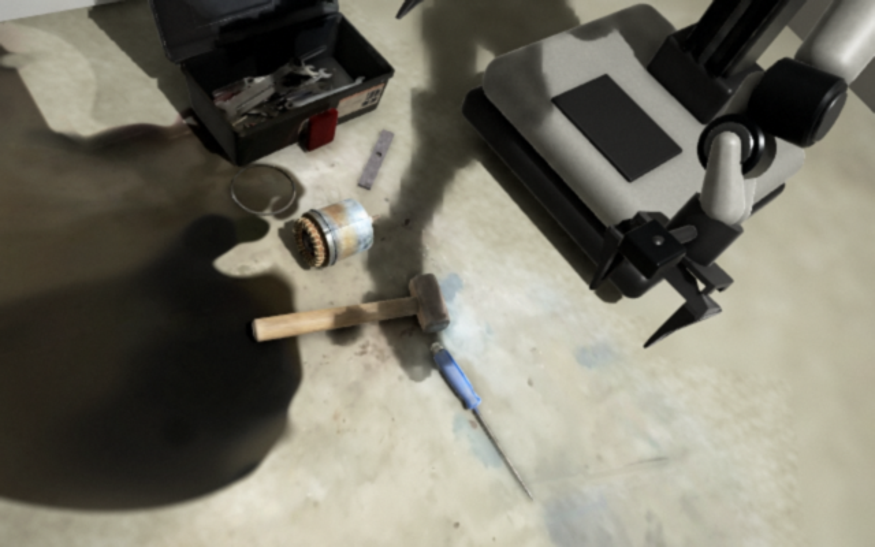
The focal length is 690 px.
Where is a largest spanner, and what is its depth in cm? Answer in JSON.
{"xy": [263, 84], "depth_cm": 122.7}
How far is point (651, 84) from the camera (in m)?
1.28
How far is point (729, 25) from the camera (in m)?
1.14
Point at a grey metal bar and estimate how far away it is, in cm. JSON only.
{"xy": [375, 164], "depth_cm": 124.7}
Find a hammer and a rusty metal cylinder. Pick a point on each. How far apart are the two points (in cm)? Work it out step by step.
Hammer: at (309, 322), depth ~ 102.8 cm
Rusty metal cylinder: at (316, 235), depth ~ 104.6 cm
Difference across the image ~ 12.9 cm
Depth difference = 104.6 - 102.8 = 1.8 cm
Straight-line distance = sqrt(difference across the image**2 + depth difference**2) = sqrt(12.9**2 + 1.8**2) = 13.0 cm
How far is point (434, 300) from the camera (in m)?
1.09
